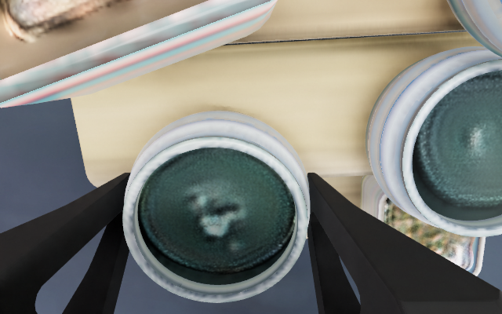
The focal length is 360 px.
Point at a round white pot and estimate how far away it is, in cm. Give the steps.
Position in the image: (201, 232)
Edges: (206, 302), (227, 110)
Span in pixels = √((227 - 206)² + (302 - 110)²) = 193 px
Actual span ≈ 6.3 cm
Distance from the camera = focal length × actual span / span in pixels = 360 × 6.3 / 193 = 11.8 cm
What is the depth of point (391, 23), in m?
0.093
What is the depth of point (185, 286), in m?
0.118
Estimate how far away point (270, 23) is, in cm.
9.2
